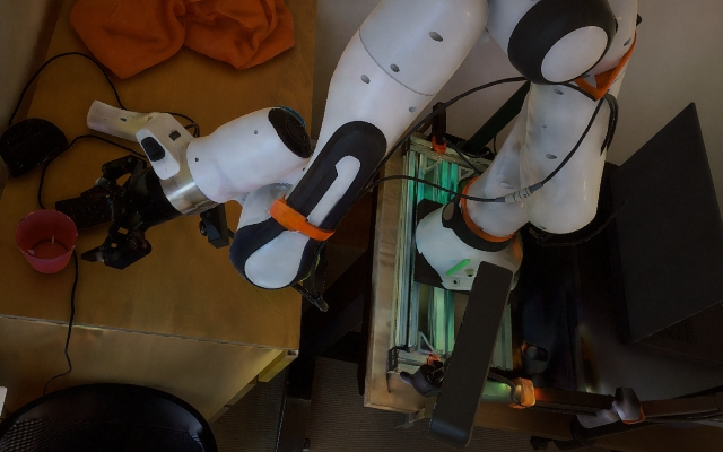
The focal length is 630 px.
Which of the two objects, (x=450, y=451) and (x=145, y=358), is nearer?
(x=145, y=358)

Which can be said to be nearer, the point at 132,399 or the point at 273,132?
the point at 273,132

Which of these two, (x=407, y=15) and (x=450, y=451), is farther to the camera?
(x=450, y=451)

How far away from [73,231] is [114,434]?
17.77 inches

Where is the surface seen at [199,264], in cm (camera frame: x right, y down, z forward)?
(-26.5, 6.4, 102.4)

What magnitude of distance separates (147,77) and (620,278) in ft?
3.087

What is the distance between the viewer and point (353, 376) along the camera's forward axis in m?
1.868

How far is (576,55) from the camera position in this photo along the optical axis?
0.596m

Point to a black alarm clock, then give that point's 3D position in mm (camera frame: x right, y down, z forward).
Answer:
(46, 141), at (-488, -131, 972)

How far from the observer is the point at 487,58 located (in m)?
1.647

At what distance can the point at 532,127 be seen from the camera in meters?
0.842

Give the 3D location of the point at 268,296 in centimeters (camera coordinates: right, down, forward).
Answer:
(-15.6, 11.8, 104.8)

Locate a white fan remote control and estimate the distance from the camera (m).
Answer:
(122, 130), 1.047 m

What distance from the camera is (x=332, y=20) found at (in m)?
1.538

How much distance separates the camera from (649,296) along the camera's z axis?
1.070 meters

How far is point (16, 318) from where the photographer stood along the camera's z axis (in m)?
0.903

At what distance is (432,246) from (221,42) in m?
0.556

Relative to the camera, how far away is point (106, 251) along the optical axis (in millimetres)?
825

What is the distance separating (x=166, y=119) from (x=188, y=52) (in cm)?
46.4

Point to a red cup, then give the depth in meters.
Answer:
(51, 236), 0.937 meters
